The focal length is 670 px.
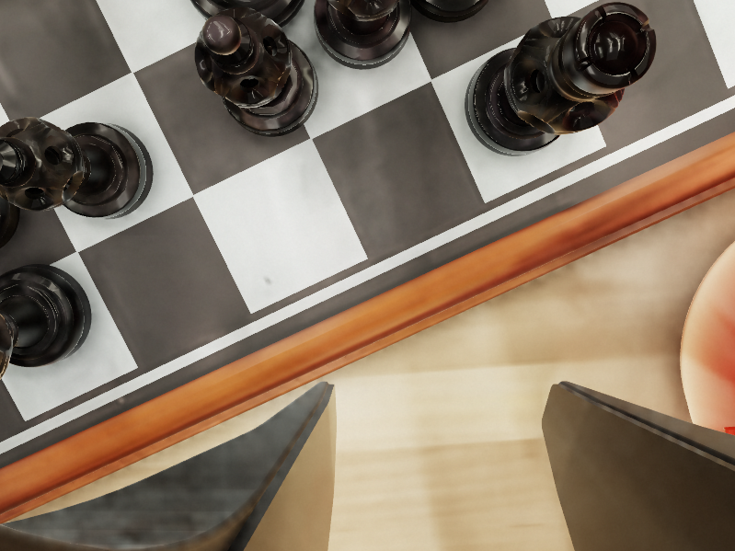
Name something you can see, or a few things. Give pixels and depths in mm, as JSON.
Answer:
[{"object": "black rook", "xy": [542, 82], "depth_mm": 155}, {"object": "black pawn", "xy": [274, 96], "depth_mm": 157}]

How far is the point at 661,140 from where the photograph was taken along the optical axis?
0.200 m

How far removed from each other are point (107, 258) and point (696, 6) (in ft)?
0.626

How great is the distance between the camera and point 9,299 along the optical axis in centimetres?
19.1

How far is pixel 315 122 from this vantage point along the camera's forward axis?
199 mm

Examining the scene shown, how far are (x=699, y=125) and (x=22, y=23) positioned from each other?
202 mm

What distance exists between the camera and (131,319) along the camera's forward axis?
205 mm

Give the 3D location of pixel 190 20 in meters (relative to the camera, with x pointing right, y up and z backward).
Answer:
(-0.052, 0.075, -0.195)

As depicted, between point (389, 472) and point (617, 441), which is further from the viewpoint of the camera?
point (389, 472)

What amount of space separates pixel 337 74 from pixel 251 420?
0.390ft

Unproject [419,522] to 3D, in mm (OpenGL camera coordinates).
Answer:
(19, -88, -236)

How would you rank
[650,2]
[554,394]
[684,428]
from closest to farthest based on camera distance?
[684,428]
[554,394]
[650,2]

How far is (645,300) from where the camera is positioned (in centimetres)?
22.7

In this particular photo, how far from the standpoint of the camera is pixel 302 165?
0.201 m

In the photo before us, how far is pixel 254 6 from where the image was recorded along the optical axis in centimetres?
18.3

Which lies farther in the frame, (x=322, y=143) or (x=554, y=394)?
(x=322, y=143)

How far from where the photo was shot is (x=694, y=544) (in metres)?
0.067

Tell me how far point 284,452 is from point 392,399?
0.169 m
